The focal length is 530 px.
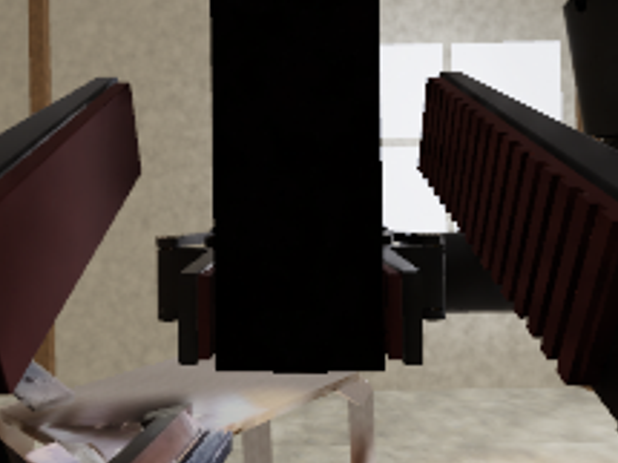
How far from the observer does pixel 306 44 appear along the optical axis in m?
0.139

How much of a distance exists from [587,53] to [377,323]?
435 mm

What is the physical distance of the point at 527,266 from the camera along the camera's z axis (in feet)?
0.239

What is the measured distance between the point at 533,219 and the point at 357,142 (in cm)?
7.6

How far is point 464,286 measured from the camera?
45.1 cm

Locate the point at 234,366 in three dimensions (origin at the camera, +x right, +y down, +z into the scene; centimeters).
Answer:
(-2.1, 3.5, 14.4)

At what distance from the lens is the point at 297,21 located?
0.139 m

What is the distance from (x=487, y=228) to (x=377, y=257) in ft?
0.193

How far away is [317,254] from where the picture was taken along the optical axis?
14.2 cm

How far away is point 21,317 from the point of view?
0.062 meters

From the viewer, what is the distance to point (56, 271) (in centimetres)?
7.2

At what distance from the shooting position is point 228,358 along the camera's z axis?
5.65 inches

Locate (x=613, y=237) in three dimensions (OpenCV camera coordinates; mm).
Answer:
(30, 0, 56)
